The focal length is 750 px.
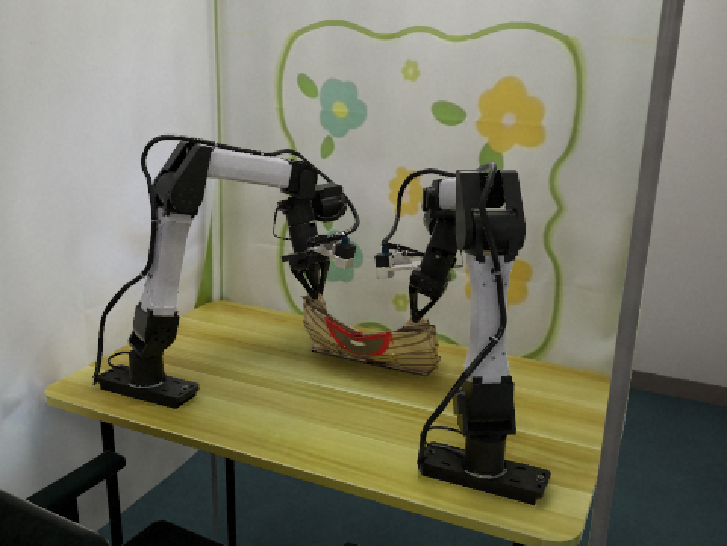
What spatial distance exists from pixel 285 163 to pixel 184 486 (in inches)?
55.00

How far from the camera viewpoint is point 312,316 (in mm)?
1564

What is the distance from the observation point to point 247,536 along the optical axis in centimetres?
220.2

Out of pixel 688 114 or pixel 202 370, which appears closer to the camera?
pixel 202 370

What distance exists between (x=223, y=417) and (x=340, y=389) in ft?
0.799

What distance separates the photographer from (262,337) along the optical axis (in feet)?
5.654

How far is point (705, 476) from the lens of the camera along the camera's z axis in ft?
8.447

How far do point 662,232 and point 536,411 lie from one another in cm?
184.8

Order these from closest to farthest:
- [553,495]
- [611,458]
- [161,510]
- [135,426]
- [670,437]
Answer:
[611,458], [553,495], [135,426], [161,510], [670,437]

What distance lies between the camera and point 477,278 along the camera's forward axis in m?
1.127

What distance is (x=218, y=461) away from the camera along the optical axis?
8.448 ft

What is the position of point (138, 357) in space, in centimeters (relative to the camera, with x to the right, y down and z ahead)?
(-42.1, 15.7, 140.2)

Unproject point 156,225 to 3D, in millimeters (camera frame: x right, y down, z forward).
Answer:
(-375, -86, 1361)

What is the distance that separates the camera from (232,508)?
200.6 cm

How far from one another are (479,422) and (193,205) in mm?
627

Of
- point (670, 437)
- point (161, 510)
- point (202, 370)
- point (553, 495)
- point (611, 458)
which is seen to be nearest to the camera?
point (611, 458)

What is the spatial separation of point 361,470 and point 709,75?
2.276m

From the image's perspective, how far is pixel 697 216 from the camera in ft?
9.626

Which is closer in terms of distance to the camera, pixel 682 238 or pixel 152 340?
pixel 152 340

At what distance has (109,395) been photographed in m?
1.434

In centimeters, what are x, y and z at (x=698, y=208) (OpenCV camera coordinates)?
(128.7, -24.7, 292.4)

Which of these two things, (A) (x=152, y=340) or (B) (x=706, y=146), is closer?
(A) (x=152, y=340)

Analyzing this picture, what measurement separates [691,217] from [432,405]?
195.0 cm
